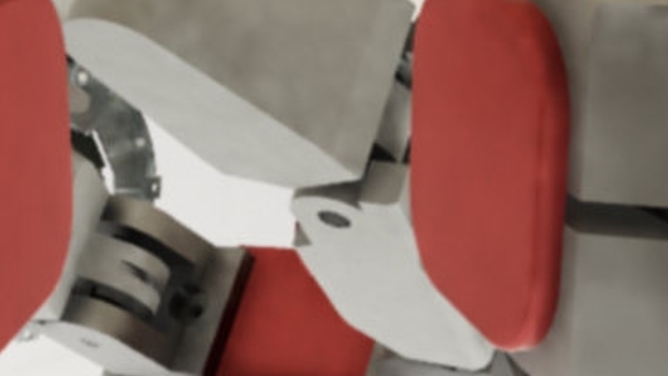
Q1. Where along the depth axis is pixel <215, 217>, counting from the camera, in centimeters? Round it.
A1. 164 centimeters

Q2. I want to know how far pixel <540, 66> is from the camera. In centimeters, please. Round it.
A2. 11 centimeters

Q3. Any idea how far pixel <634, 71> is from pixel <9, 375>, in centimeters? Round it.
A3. 122 centimeters

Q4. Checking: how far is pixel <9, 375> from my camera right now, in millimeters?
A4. 1262 millimeters

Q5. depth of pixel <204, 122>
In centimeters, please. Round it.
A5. 21 centimeters

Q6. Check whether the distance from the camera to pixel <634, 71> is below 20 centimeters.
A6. yes

